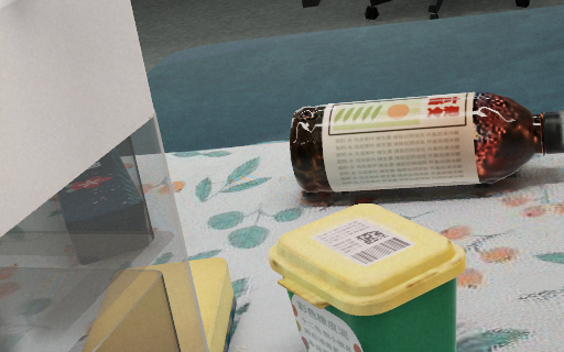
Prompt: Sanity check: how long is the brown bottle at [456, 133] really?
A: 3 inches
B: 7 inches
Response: B: 7 inches

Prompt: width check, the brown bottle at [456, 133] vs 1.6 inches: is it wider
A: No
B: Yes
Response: B: Yes

